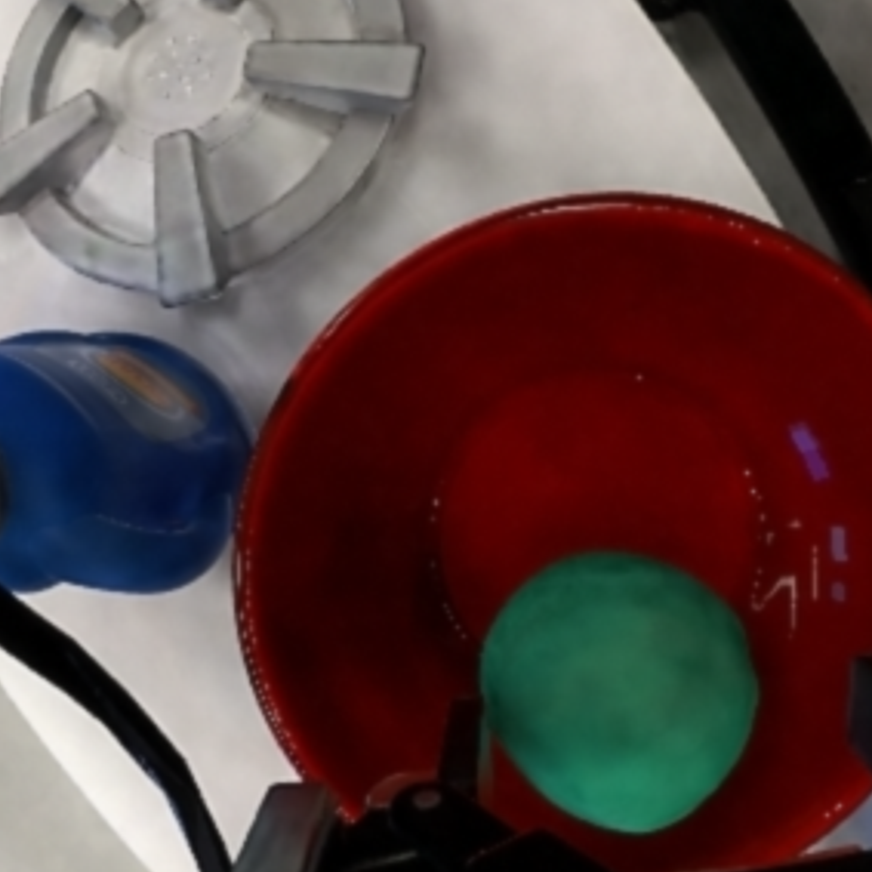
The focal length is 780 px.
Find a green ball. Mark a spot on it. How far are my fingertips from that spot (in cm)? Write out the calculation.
Where the fingertips would meet: at (666, 697), depth ≈ 16.8 cm
Green ball: at (602, 648), depth ≈ 14.8 cm
Forward = object depth - fingertip depth = 14.8 - 16.8 = -2.0 cm
Right of the fingertips ≈ -1.7 cm
Down from the fingertips ≈ -1.4 cm
Distance = √(forward² + right² + down²) = √((-2.0)² + (-1.7)² + (-1.4)²) = 3.0 cm
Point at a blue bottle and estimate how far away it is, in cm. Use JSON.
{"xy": [90, 420], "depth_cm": 13.2}
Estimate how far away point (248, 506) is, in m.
0.14
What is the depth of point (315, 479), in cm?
16.0
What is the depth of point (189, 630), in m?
0.23
